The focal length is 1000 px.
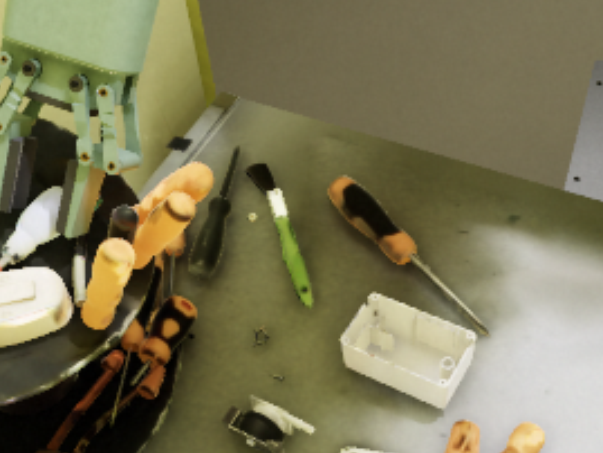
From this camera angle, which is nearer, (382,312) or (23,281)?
(23,281)

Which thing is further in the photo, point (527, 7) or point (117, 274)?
point (527, 7)

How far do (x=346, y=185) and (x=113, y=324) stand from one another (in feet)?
1.066

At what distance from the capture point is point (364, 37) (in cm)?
241.3

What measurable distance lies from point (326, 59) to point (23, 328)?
1.829 metres

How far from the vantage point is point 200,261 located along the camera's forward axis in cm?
87.3

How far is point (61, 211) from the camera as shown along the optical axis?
64.6 cm

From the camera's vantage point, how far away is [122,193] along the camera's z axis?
72.1cm

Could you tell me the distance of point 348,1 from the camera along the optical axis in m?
2.514

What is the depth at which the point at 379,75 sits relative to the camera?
231.5 cm

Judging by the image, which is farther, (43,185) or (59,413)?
(59,413)

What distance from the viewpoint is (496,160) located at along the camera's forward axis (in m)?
2.101

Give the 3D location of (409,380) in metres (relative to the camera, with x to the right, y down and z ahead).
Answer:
(0.082, 0.117, 0.763)

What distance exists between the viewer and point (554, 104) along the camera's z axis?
7.216 ft

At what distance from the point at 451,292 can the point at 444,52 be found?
1585mm

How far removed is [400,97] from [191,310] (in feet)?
4.932

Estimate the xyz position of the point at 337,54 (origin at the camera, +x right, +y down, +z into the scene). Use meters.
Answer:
(0.084, -0.405, 2.377)
